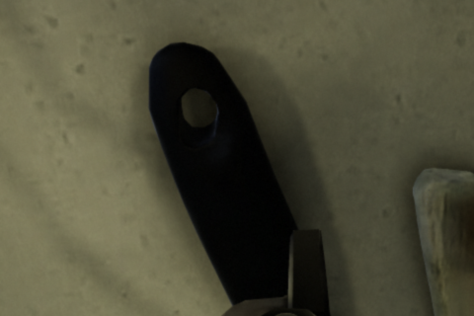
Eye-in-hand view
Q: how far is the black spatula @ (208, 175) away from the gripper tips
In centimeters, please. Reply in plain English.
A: The black spatula @ (208, 175) is located 6.6 centimeters from the end effector's fingertips.
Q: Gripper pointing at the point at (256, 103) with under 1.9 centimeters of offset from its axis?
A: no
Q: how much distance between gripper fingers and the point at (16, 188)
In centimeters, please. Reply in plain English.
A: From the end effector fingertips to the point at (16, 188) it is 13.1 centimeters.
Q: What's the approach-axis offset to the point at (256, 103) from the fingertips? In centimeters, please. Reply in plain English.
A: Along the gripper's pointing direction, the point at (256, 103) lies ahead of the fingertips by 6.4 centimeters.
